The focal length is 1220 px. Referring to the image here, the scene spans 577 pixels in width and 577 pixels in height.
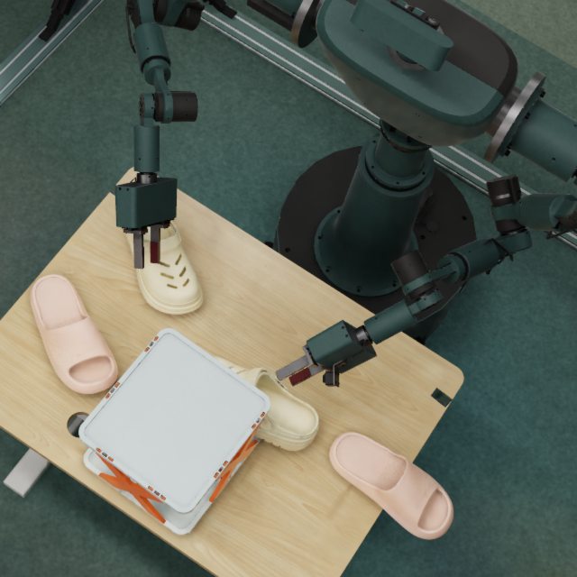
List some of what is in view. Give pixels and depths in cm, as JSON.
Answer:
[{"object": "pink slide", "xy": [416, 512], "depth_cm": 221.8}]

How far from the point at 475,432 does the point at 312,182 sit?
0.739 meters

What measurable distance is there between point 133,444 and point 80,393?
254 mm

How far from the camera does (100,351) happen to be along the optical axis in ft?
7.497

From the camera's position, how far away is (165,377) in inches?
84.89

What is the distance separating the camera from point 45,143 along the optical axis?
3.240 m

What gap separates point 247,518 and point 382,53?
2.884 feet

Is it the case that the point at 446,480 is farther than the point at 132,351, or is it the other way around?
the point at 446,480

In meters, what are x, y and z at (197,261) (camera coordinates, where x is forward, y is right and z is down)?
(2.447, -0.181, -0.055)

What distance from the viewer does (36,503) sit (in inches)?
112.15

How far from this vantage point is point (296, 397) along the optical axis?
2.349 meters

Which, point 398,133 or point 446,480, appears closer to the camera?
point 398,133

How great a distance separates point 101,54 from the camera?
3372mm

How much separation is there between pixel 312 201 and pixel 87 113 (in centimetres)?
74.1

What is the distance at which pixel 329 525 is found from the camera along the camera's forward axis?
2.253m

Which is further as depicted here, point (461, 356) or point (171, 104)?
point (461, 356)

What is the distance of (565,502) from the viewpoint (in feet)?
9.784

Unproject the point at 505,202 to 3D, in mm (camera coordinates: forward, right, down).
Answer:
(2259, 401, -159)
